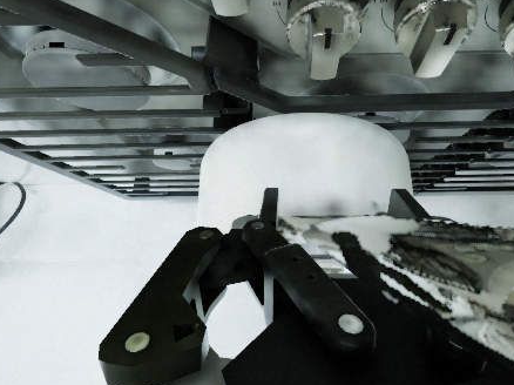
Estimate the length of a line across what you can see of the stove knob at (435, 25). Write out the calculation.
Real size ≈ 3.8 cm
Opposite edges: (403, 2), (460, 44)
Apparent size = √((460 − 403)² + (44 − 2)²) = 71 px
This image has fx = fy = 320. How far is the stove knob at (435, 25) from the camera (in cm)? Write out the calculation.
Depth = focal length × real size ÷ apparent size = 320 × 3.8 ÷ 71 = 17.1 cm
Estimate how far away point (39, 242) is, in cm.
62.2
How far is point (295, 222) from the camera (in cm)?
19.0
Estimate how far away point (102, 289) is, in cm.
62.5
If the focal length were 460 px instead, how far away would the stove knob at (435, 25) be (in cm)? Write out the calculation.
Depth = focal length × real size ÷ apparent size = 460 × 3.8 ÷ 71 = 24.6 cm
